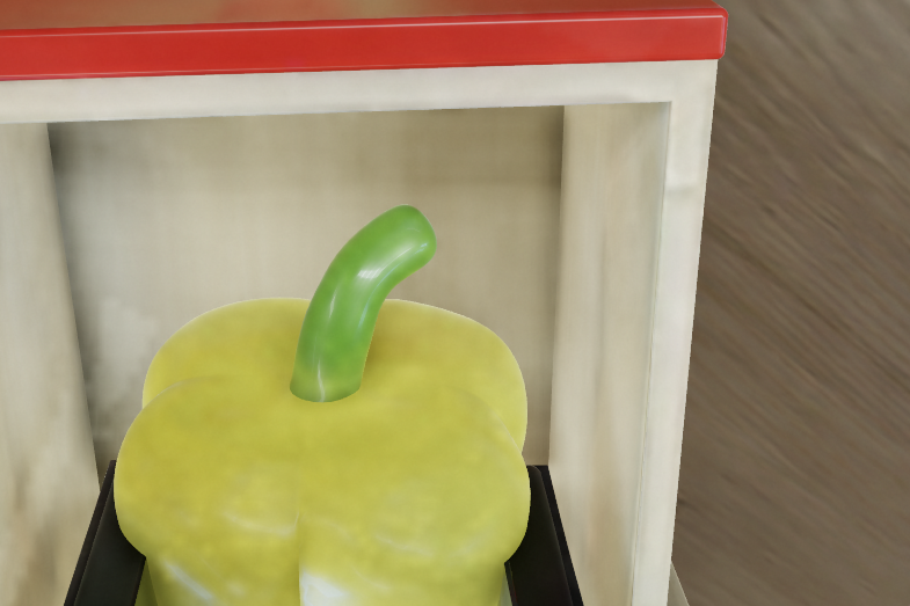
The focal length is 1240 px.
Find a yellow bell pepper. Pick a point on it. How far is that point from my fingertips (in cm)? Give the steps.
Where the fingertips would meet: at (329, 518), depth ~ 15.4 cm
Yellow bell pepper: at (372, 493), depth ~ 12.3 cm
Ahead = object depth - fingertip depth = 12.3 - 15.4 = -3.1 cm
Right of the fingertips ~ 0.5 cm
Down from the fingertips ~ -0.7 cm
Straight-line distance = sqrt(ahead**2 + right**2 + down**2) = sqrt((-3.1)**2 + 0.5**2 + (-0.7)**2) = 3.2 cm
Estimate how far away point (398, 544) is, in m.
0.121
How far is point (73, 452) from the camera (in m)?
0.261
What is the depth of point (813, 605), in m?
0.316
